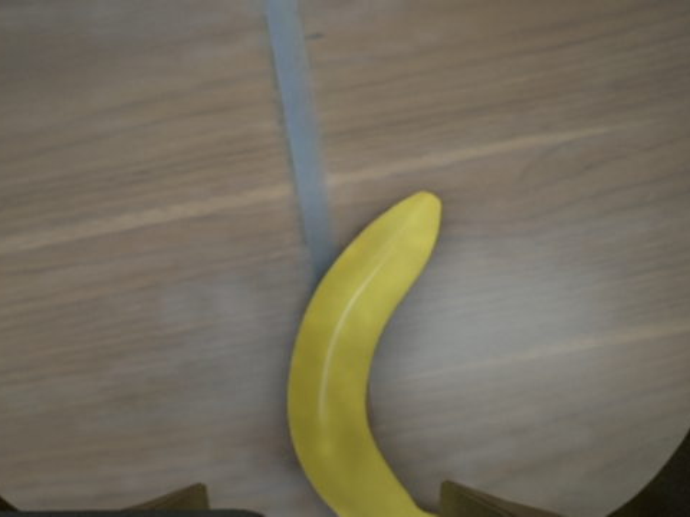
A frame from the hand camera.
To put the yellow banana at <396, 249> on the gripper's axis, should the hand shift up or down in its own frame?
Up.
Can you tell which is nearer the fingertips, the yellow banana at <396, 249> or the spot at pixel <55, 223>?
The yellow banana at <396, 249>.
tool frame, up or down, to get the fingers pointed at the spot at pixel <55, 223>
Up.
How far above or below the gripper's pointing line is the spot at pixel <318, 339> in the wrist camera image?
0.007 m up.
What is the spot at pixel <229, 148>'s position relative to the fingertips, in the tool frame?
0.051 m to the left, 0.077 m up, 0.157 m forward.
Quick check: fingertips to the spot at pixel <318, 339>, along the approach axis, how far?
0.077 m.
